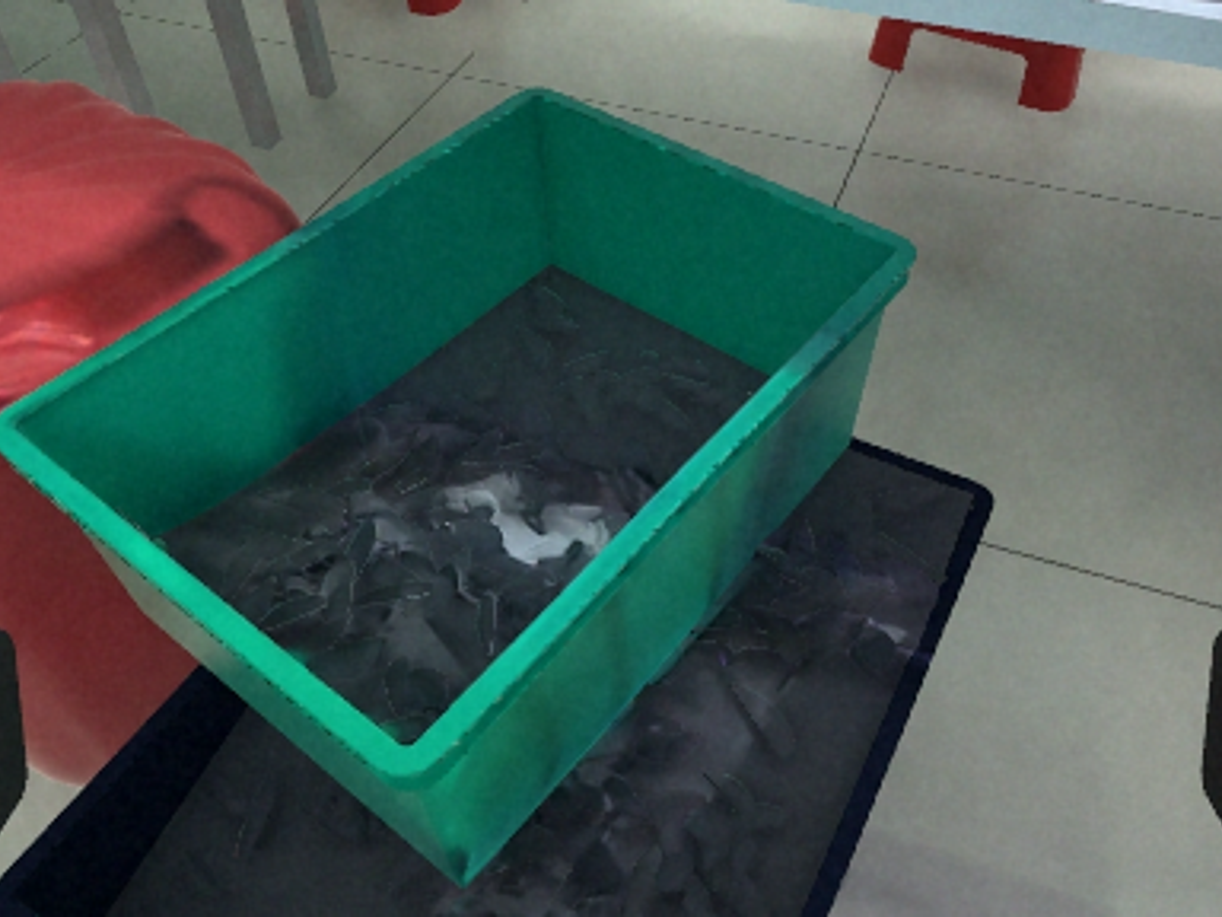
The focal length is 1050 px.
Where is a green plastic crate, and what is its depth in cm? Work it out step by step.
Position in the image: (447, 533)
Edges: (213, 674), (676, 140)
Apparent size = √((676 - 213)² + (674 - 140)²) = 707 px
Real size ≈ 57.2 cm
Depth = focal length · real size / apparent size = 1050 · 57.2 / 707 = 85.0 cm
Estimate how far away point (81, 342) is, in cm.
76.4
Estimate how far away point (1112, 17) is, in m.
0.57
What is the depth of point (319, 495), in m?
0.88
